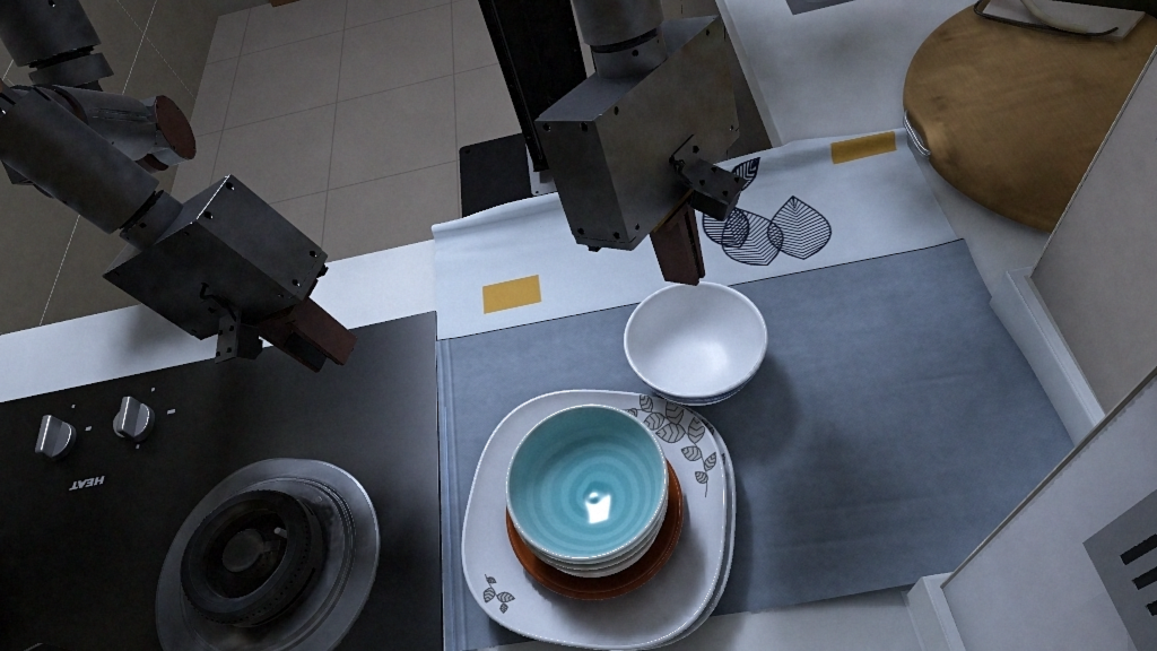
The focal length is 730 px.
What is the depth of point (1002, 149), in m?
0.71
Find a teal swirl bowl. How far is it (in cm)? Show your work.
Location: (567, 503)
Edges: (528, 542), (646, 425)
Apparent size = √((646 - 528)² + (542 - 425)²) = 166 px
Real size ≈ 11.9 cm
Depth = focal length × real size / apparent size = 730 × 11.9 / 166 = 52.3 cm
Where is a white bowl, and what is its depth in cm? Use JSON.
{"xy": [673, 352], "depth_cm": 65.9}
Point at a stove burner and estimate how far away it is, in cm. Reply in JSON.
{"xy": [296, 523], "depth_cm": 60.2}
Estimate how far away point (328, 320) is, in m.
0.56
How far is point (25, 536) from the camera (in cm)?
69.6
